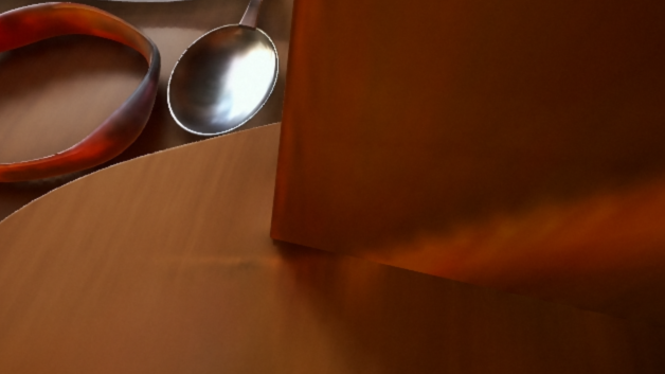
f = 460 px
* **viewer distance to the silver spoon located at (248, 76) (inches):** 7.6
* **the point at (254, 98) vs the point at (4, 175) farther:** point at (254, 98)
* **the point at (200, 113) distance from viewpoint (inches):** 6.9
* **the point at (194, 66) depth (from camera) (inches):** 7.4
